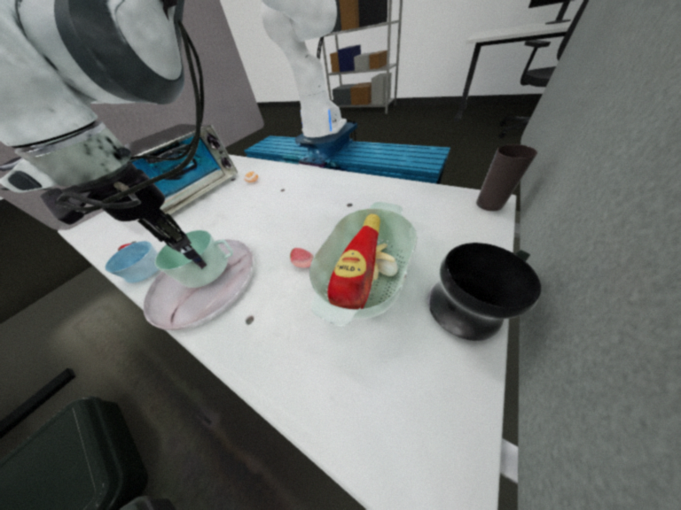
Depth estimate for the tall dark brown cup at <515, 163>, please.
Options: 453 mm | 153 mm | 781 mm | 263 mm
453 mm
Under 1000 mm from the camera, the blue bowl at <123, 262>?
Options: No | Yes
Yes
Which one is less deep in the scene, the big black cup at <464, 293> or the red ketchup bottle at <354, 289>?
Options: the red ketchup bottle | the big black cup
the big black cup
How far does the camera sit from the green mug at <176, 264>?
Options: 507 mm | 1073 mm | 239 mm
507 mm
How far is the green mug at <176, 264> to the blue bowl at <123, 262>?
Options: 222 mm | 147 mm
222 mm
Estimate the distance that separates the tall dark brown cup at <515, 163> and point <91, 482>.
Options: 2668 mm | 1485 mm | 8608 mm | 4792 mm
1485 mm
